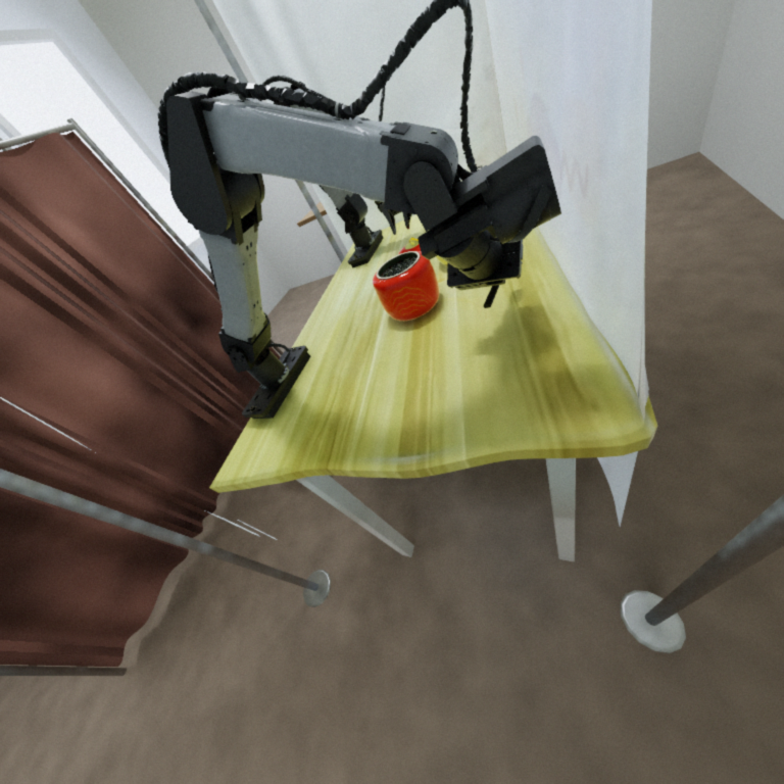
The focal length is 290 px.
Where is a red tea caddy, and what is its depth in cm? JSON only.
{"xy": [410, 288], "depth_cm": 55.6}
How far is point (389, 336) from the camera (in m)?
0.61
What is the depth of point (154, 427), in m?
1.32
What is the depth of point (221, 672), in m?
1.03
